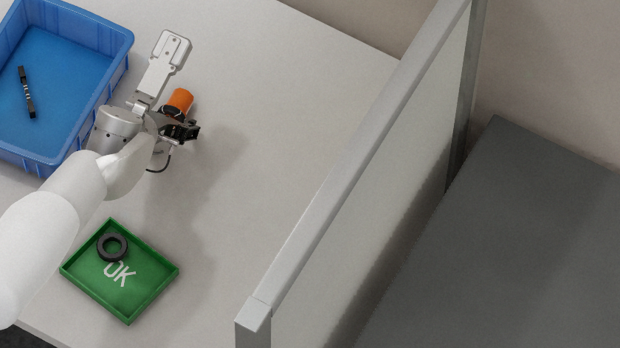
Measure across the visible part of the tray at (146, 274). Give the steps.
Actual size ~ 10.7 cm
Edges: (95, 300), (142, 240)
Size in pixels = sqrt((142 - 95)**2 + (300 - 240)**2) = 76 px
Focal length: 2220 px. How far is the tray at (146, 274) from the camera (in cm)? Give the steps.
Distance = focal length * actual size / size in pixels = 2220 * 10.7 / 76 = 312.6 cm
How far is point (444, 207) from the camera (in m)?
3.051
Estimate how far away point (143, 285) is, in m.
2.970
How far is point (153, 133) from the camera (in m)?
2.893
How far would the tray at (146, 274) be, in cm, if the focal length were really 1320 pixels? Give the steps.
Distance = focal length * actual size / size in pixels = 1320 * 10.7 / 76 = 185.8 cm
